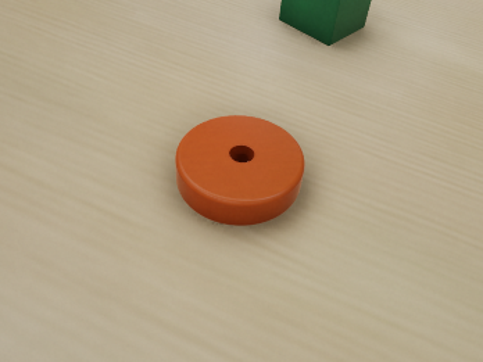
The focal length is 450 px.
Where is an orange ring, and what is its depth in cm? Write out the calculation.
Location: (247, 182)
Endpoints: (176, 170), (303, 170)
Span in pixels = 303 - 176 = 127 px
Physical span ≈ 3.5 cm
Depth = focal length * physical span / span in pixels = 450 * 3.5 / 127 = 12.4 cm
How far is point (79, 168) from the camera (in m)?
0.13
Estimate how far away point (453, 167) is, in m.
0.15
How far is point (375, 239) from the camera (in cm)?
12.6
